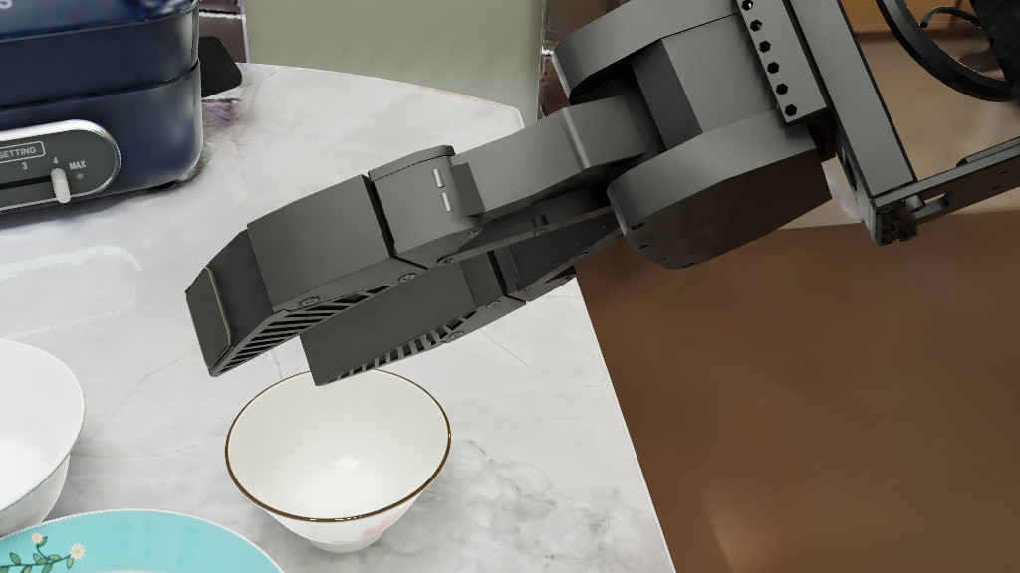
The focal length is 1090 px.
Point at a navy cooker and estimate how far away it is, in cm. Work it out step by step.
Pixel: (166, 50)
Edges: (95, 27), (108, 91)
Span in the image = √((108 - 95)² + (91 - 27)²) = 65 px
True span ≈ 4.8 cm
Distance from the camera = focal length · true span / span in the image = 1090 · 4.8 / 65 = 80.5 cm
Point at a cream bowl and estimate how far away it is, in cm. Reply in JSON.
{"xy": [316, 481], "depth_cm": 60.1}
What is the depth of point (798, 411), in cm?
182.1
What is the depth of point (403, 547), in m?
0.59
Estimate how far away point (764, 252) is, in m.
2.21
